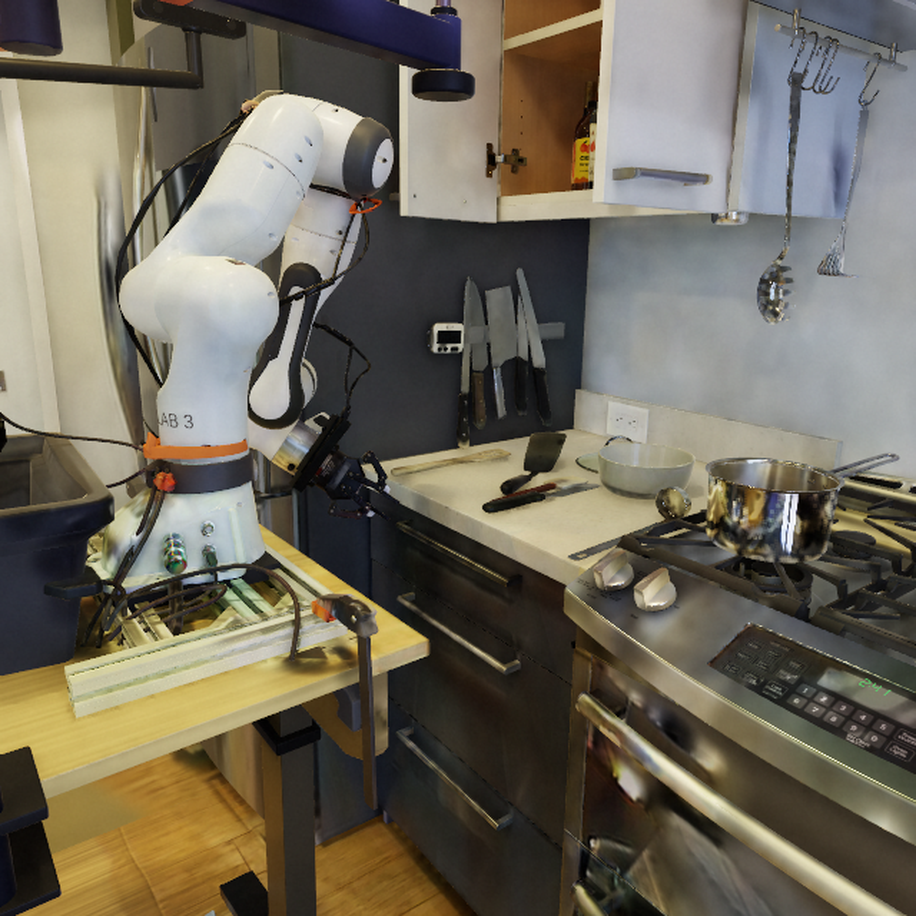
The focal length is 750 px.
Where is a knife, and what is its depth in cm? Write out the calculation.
Pixel: (540, 390)
Endpoints: (524, 277), (547, 426)
Apparent size = √((547 - 524)² + (426 - 277)²) = 151 px
Physical size ≈ 36.4 cm
Depth = focal length × physical size / apparent size = 750 × 36.4 / 151 = 180.8 cm
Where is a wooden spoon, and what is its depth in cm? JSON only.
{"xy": [432, 464], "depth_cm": 154.9}
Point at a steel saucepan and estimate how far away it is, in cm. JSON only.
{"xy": [740, 490], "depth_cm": 97.4}
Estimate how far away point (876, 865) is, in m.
0.74
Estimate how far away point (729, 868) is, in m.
0.89
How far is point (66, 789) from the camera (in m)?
0.65
